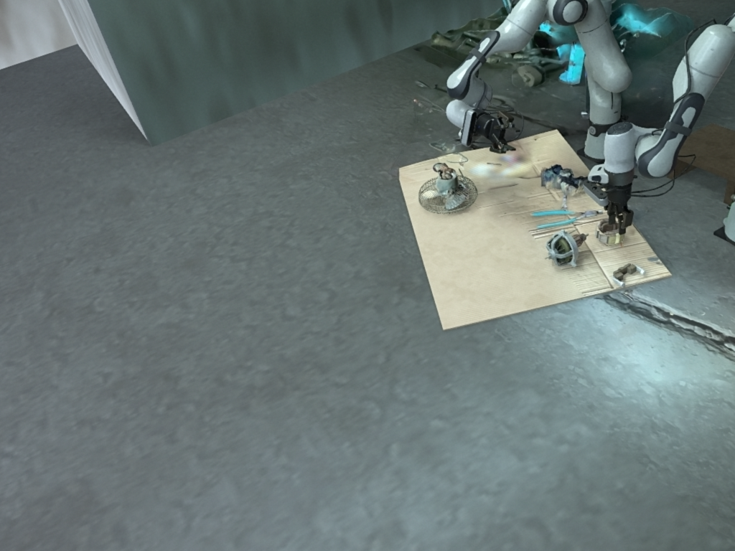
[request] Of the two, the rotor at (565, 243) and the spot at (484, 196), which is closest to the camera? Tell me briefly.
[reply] The rotor at (565, 243) is closer to the camera.
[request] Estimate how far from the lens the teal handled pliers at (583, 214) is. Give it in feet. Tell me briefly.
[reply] I'd say 7.6 feet.
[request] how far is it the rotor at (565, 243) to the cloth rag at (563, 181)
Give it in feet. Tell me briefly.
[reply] About 1.5 feet apart.
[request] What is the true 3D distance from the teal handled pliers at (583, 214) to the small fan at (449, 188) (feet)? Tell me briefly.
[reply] The distance is about 1.6 feet.
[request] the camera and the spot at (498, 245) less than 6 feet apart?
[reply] No.
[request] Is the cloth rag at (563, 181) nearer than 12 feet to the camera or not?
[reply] Yes.
